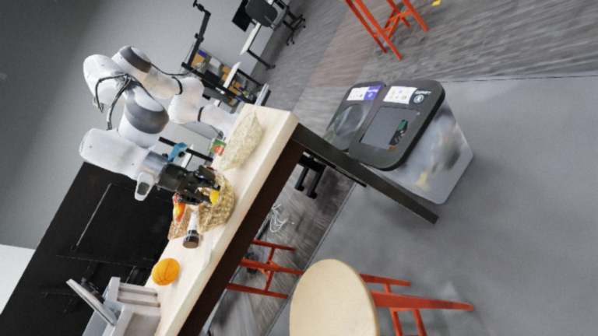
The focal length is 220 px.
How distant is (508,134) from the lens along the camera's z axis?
1040mm

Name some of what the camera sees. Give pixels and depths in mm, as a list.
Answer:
- stool (269, 267): 1526 mm
- pale yellow basket (254, 127): 673 mm
- brown basket (229, 205): 597 mm
- waste bin (409, 154): 820 mm

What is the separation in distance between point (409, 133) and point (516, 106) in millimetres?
699

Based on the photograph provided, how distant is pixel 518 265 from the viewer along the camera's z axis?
84.1 centimetres

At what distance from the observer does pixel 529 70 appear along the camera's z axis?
1075 mm

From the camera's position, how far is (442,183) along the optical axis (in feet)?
3.45

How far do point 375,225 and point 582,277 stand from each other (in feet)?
2.64

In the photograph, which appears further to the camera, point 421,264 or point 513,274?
point 421,264

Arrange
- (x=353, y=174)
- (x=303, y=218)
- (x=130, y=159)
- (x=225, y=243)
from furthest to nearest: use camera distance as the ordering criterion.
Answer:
(x=303, y=218) → (x=353, y=174) → (x=225, y=243) → (x=130, y=159)

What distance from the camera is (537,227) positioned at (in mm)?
844

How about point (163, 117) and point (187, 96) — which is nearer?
point (163, 117)

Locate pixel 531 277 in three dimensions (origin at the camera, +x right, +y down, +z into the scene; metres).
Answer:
(0.859, 0.404, 0.805)

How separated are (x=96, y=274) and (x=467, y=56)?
10.328ft

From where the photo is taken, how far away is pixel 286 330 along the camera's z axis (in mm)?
1610

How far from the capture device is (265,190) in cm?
66.0

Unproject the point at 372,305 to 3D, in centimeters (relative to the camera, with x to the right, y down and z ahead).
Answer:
(18.3, 34.3, 54.4)

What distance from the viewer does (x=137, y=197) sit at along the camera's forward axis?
54.5 cm

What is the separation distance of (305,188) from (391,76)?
1249 millimetres
